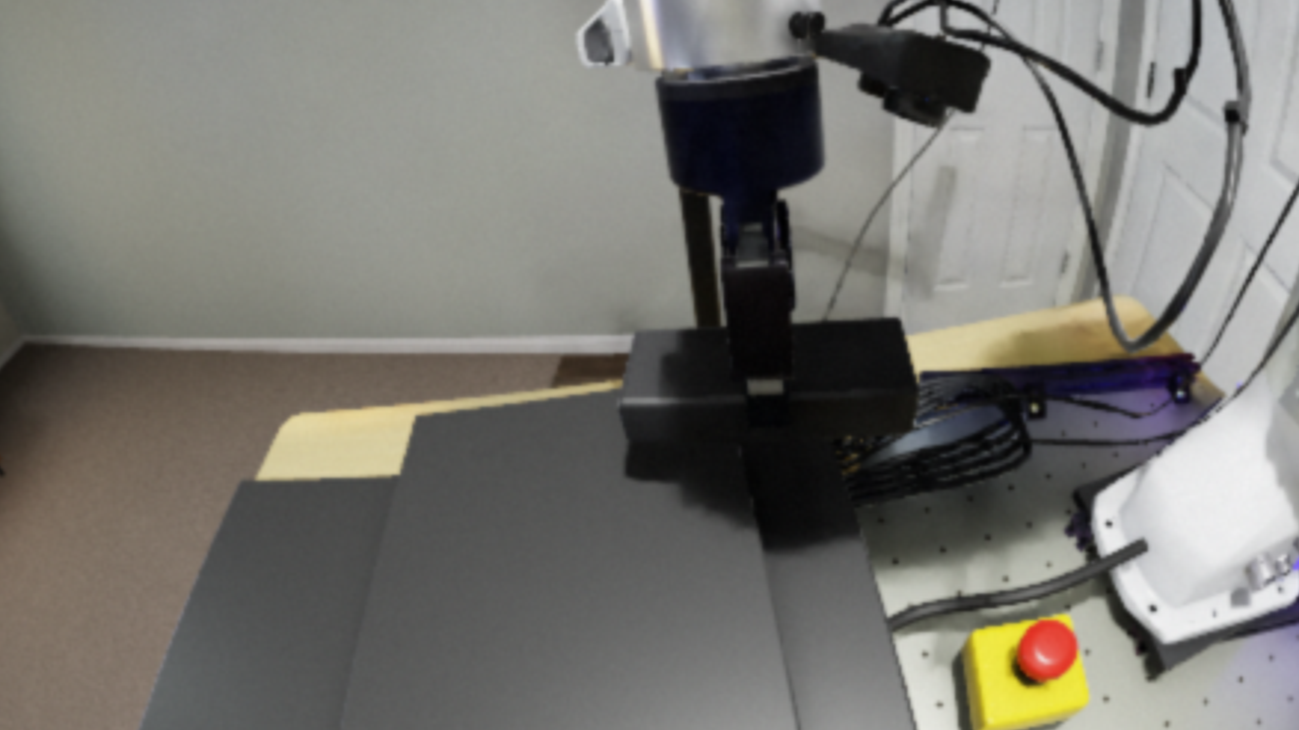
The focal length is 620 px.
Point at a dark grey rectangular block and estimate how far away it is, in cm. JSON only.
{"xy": [674, 369], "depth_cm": 33.7}
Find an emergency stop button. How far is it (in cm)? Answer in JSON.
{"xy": [1024, 669], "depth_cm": 24.9}
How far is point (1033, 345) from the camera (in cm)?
56.9
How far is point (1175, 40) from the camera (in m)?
1.087
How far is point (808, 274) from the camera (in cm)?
203.4
